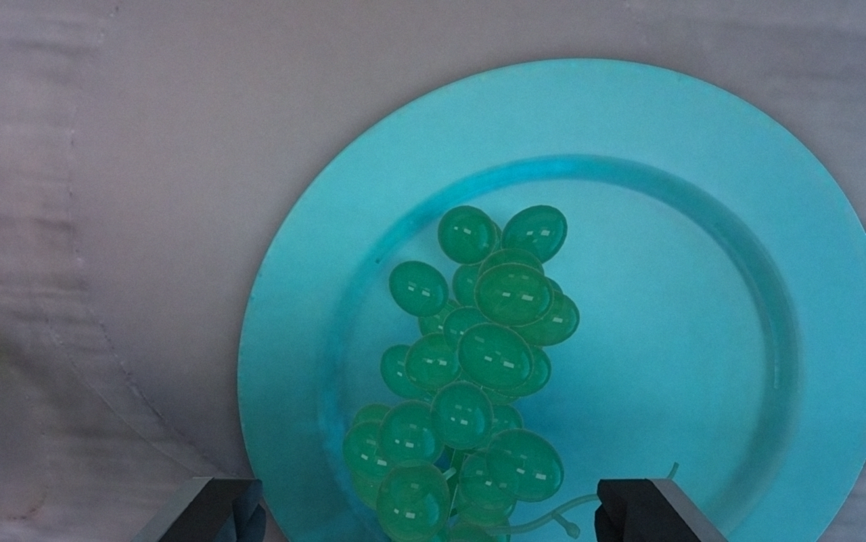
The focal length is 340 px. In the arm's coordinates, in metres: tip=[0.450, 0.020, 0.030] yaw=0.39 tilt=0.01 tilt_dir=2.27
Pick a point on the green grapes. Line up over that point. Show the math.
Green grapes: pixel (512, 322)
Where the gripper would land: (430, 464)
Gap right in the picture ≈ 0.020 m
Gap up in the picture ≈ 0.038 m
Picture right, in the arm's axes = (cos(yaw), sin(yaw)) = (cos(0.39), sin(0.39)) = (0.925, 0.380)
Picture up, in the arm's axes = (-sin(yaw), cos(yaw)) = (-0.380, 0.925)
Move = gap right × picture right + gap up × picture up = 0.020 × (0.925, 0.380) + 0.038 × (-0.380, 0.925) = (0.004, 0.043) m
New position = tip + move = (0.450, 0.020) + (0.004, 0.043) = (0.454, 0.063) m
Length of the move = √(0.004² + 0.043²) = 0.043 m
Lined up before the move (within 0.02 m)? 0.043 ≥ 0.02, so no
